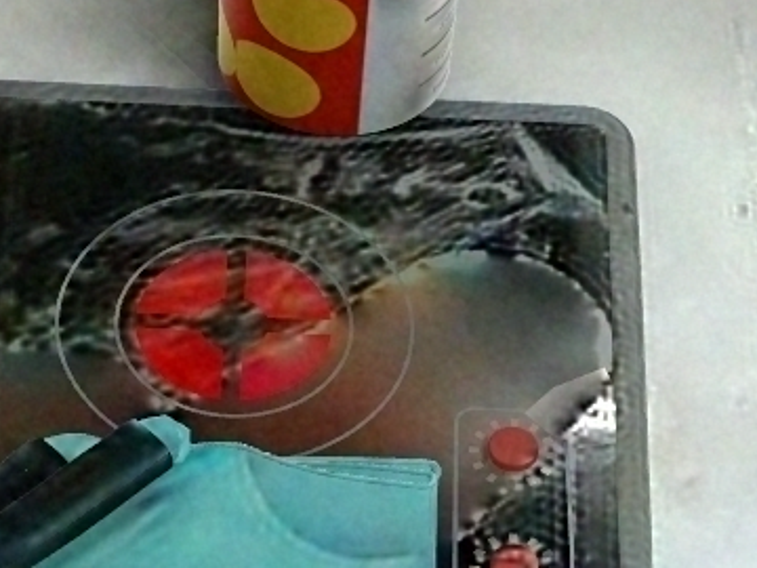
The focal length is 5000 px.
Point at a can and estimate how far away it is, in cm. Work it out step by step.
Location: (270, 22)
Edge pixels: (219, 23), (451, 42)
Span in pixels = √((451 - 219)² + (42 - 23)²) = 233 px
Actual span ≈ 6.2 cm
Depth = focal length × actual span / span in pixels = 5000 × 6.2 / 233 = 133.0 cm
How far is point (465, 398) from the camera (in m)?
1.26
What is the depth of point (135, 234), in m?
1.29
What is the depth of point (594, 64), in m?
1.35
